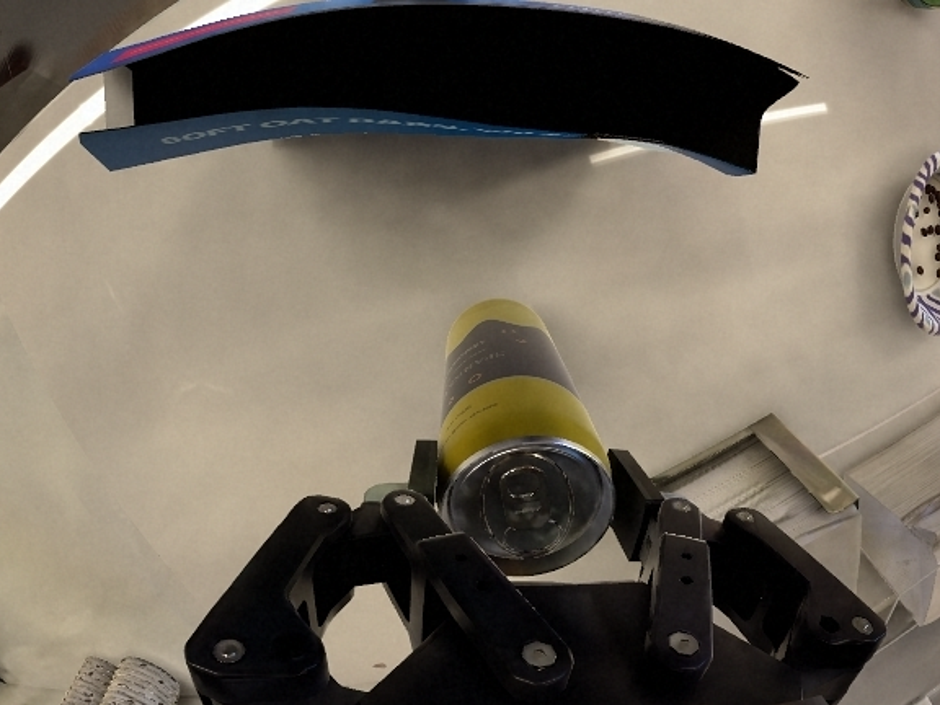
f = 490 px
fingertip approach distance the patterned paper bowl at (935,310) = 0.111 m
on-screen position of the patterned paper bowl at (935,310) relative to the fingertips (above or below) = above
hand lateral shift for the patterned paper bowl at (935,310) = 0.380 m to the right
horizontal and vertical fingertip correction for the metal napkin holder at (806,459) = 0.216 m to the right; 0.048 m down
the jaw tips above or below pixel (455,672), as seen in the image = above
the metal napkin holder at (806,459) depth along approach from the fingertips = 0.084 m
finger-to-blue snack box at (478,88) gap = 0.200 m
